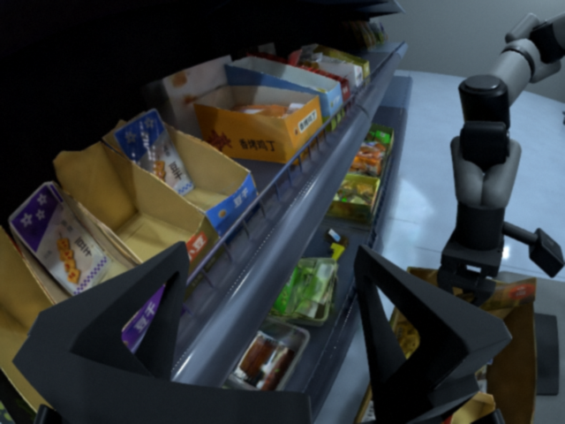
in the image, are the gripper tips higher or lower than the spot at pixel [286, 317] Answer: Higher
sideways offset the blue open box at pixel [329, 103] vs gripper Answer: 0.088 metres to the right
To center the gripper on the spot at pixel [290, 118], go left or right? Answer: Right
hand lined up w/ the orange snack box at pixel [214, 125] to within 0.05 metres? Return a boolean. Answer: False
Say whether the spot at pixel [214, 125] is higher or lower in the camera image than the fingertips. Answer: Higher
